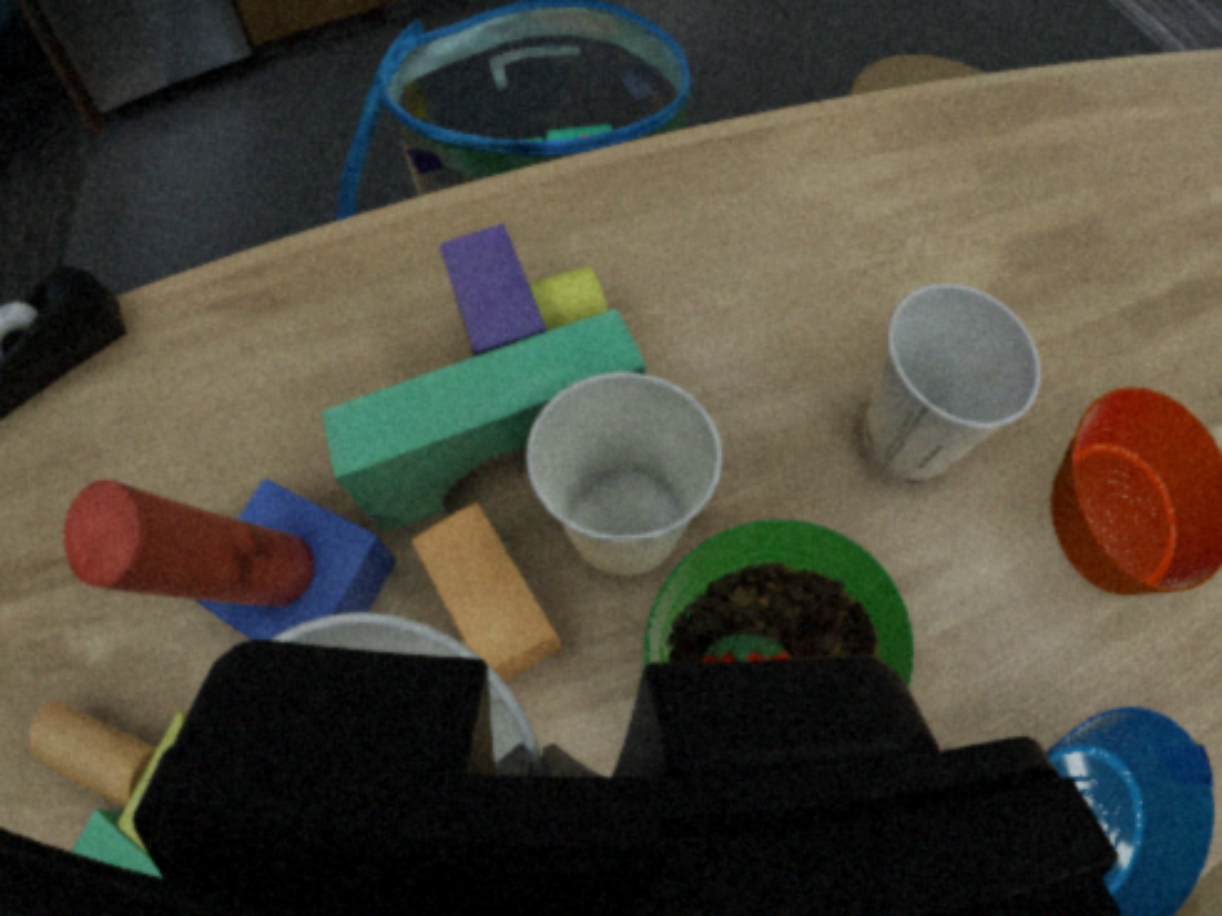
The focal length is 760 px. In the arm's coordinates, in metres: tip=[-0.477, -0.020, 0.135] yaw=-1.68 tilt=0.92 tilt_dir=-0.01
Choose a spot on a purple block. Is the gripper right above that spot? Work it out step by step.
Purple block: at (496, 265)
Where the gripper would land: (584, 772)
Offset right in the picture ≈ -0.042 m
Offset up in the picture ≈ 0.239 m
Picture right, in the arm's axes = (cos(yaw), sin(yaw)) = (cos(-1.68), sin(-1.68)) = (-0.109, -0.994)
Picture up, in the arm's axes = (-sin(yaw), cos(yaw)) = (0.994, -0.109)
Move = offset right · picture right + offset up · picture up = -0.042 · (-0.109, -0.994) + 0.239 · (0.994, -0.109) = (0.242, 0.016) m
New position = tip + move = (-0.477, -0.020) + (0.242, 0.016) = (-0.235, -0.004) m
Distance to move = √(0.242² + 0.016²) = 0.243 m
Lined up (within 0.02 m)? 0.243 ≥ 0.02, so no
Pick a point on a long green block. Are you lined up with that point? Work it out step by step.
Long green block: at (421, 434)
Where the gripper would land: (584, 772)
Offset right in the picture ≈ -0.070 m
Offset up in the picture ≈ 0.143 m
Picture right, in the arm's axes = (cos(yaw), sin(yaw)) = (cos(-1.68), sin(-1.68)) = (-0.109, -0.994)
Picture up, in the arm's axes = (-sin(yaw), cos(yaw)) = (0.994, -0.109)
Move = offset right · picture right + offset up · picture up = -0.070 · (-0.109, -0.994) + 0.143 · (0.994, -0.109) = (0.150, 0.054) m
New position = tip + move = (-0.477, -0.020) + (0.150, 0.054) = (-0.327, 0.034) m
Distance to move = √(0.150² + 0.054²) = 0.159 m
Lined up (within 0.02 m)? 0.159 ≥ 0.02, so no
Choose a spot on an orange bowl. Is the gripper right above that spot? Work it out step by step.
Orange bowl: at (1138, 538)
Where the gripper would land: (584, 772)
Offset right in the picture ≈ 0.322 m
Offset up in the picture ≈ 0.093 m
Picture right, in the arm's axes = (cos(yaw), sin(yaw)) = (cos(-1.68), sin(-1.68)) = (-0.109, -0.994)
Picture up, in the arm's axes = (-sin(yaw), cos(yaw)) = (0.994, -0.109)
Move = offset right · picture right + offset up · picture up = 0.322 · (-0.109, -0.994) + 0.093 · (0.994, -0.109) = (0.057, -0.330) m
New position = tip + move = (-0.477, -0.020) + (0.057, -0.330) = (-0.420, -0.350) m
Distance to move = √(0.057² + (-0.330)²) = 0.335 m
Lined up (within 0.02 m)? 0.335 ≥ 0.02, so no
